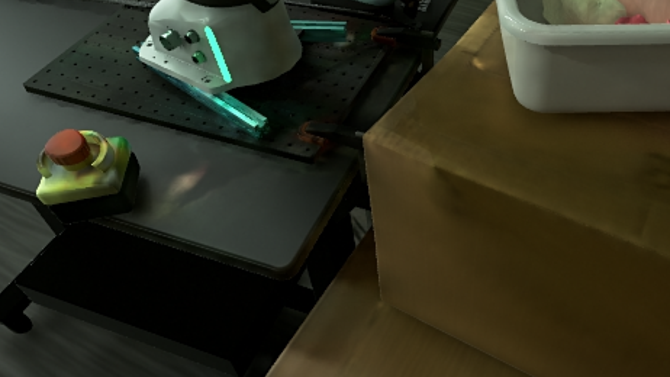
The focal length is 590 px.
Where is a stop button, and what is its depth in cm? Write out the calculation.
Location: (84, 164)
Edges: (88, 130), (88, 220)
Apparent span = 220 - 130 = 90 px
True span ≈ 10.0 cm
Depth = focal length * true span / apparent span = 590 * 10.0 / 90 = 65.6 cm
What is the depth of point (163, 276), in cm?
131.1
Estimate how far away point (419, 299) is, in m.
0.63
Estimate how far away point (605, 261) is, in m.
0.44
